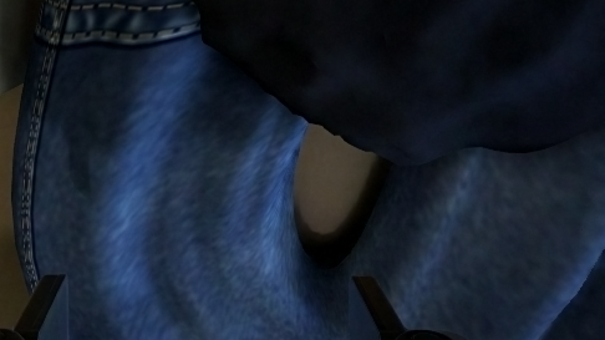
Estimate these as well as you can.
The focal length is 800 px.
Q1. How would you describe where point <5, 184> is, relative to the fingers, on all three gripper axes, in cm? Round it.
A1. Left by 7 centimeters, up by 1 centimeter, forward by 9 centimeters.

Q2. To center the gripper on point <169, 285>, go left or right?
A2. Left.

Q3. Does the TCP fall short of point <169, 285> after 2 centimeters along its heading?
A3. Yep.

